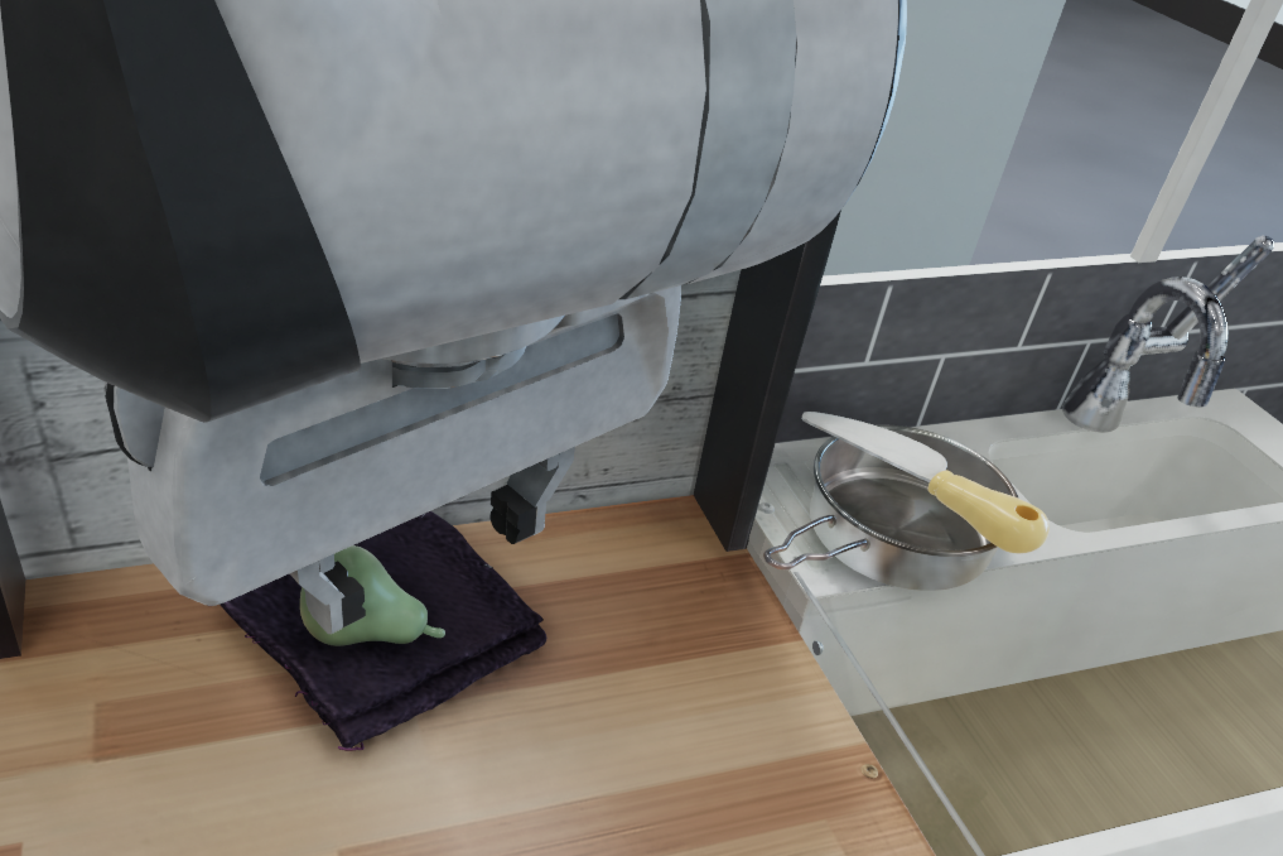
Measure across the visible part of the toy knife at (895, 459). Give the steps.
True size ≈ 13.0 cm
Edges: (809, 411), (1044, 542)
Size in the image = √((1044 - 809)² + (542 - 411)²) = 269 px
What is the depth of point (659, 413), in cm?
51.7
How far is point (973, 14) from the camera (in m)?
1.029
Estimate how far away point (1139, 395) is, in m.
0.631
